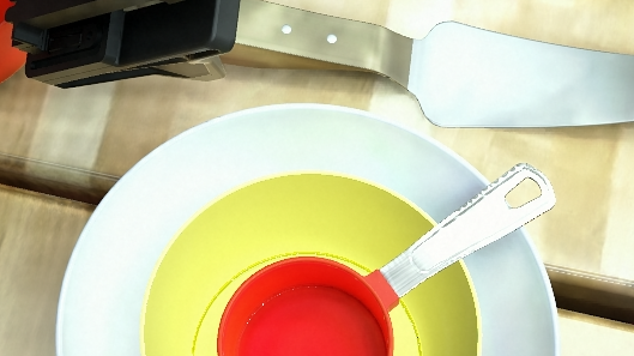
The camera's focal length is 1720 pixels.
Q: I want the one farther from the camera, the red measuring cup near (327, 348) or the utensil near (493, 77).
A: the utensil
Q: Which sits closer to the camera, point (517, 302) or point (444, 104), in this frame?
A: point (517, 302)
Q: how far is the red measuring cup near (327, 348) from the utensil near (493, 77) in real life
I need it in cm. A rough figure will do.
A: 16 centimeters
Q: Tell me how far into the scene point (4, 267) sits, measured from the camera. I need it in cm. A rough figure will do.
A: 67 centimeters
Q: For this image, determine the depth of point (65, 144). I need it in cm. A rough figure will do.
A: 70 centimeters
Q: Which is closest to the camera between point (72, 261) and point (526, 20)?
A: point (72, 261)
Q: Tell me the distance from the camera to point (34, 245). I need it in cm. A rough figure will do.
A: 68 centimeters
Q: Not the pixel distance, the real one: how far is point (526, 20) from point (34, 245), in cm? A rough figure will do.
A: 23 centimeters
